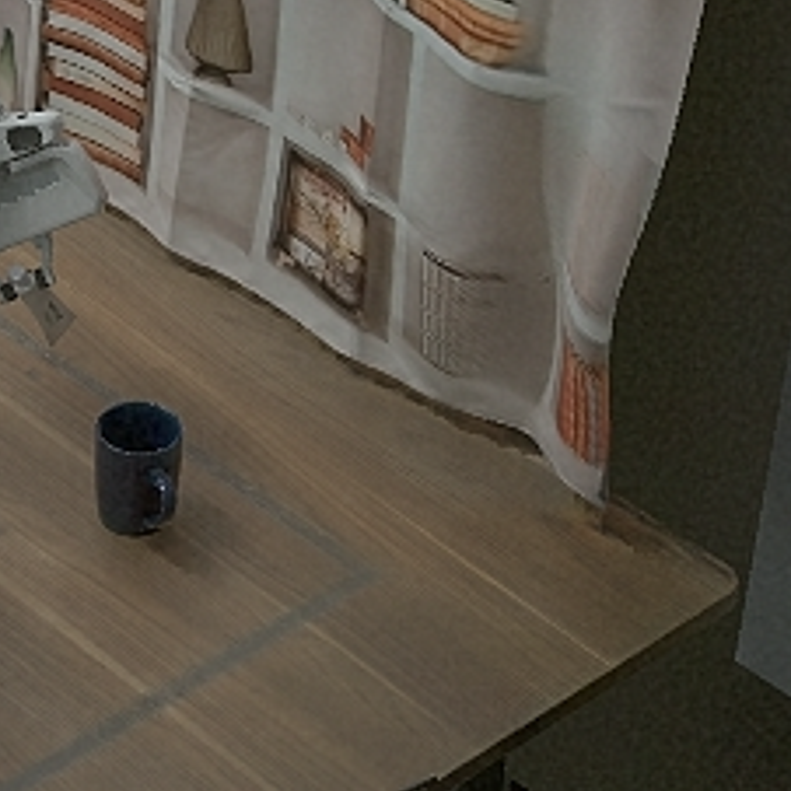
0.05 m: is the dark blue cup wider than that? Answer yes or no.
Yes.
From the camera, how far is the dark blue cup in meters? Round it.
3.5 m.
